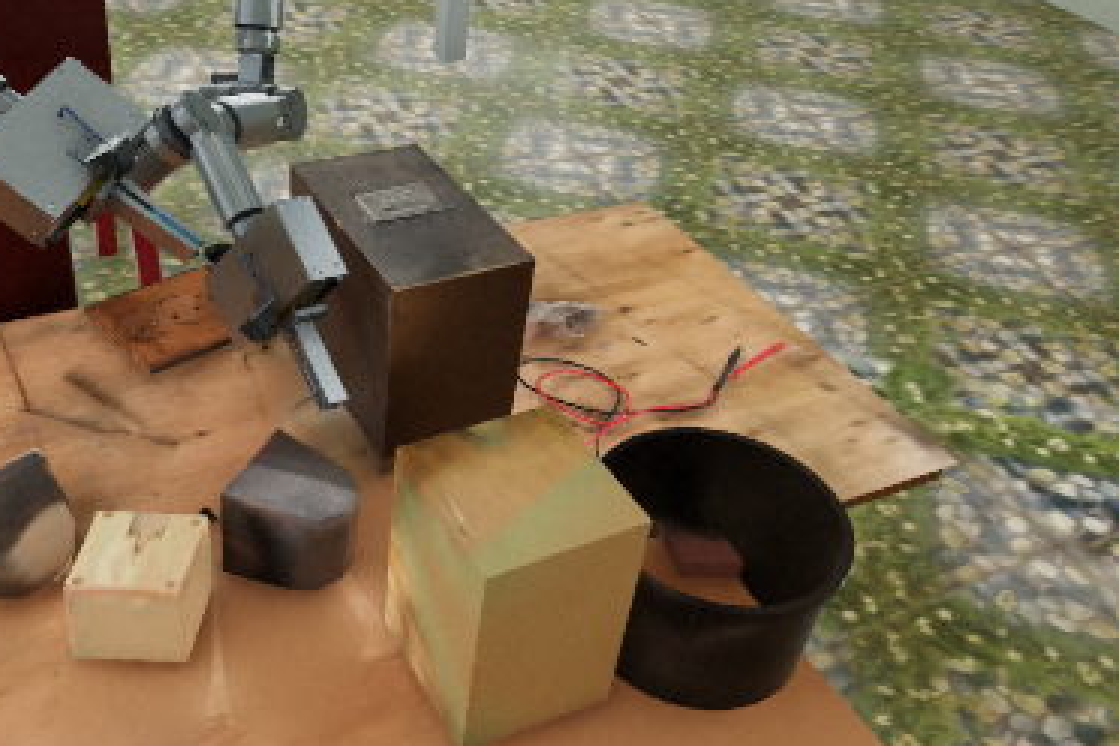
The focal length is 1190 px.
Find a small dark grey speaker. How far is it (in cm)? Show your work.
Pixel: (296, 497)
Edge pixels: (279, 586), (297, 440)
Apparent size = √((297 − 279)² + (586 − 440)²) = 147 px
Physical size ≈ 13.4 cm
Depth = focal length × physical size / apparent size = 1190 × 13.4 / 147 = 108.5 cm
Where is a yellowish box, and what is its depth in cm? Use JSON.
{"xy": [494, 642], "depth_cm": 89.7}
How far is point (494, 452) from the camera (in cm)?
94.9
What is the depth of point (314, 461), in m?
1.093
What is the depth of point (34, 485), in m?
1.045
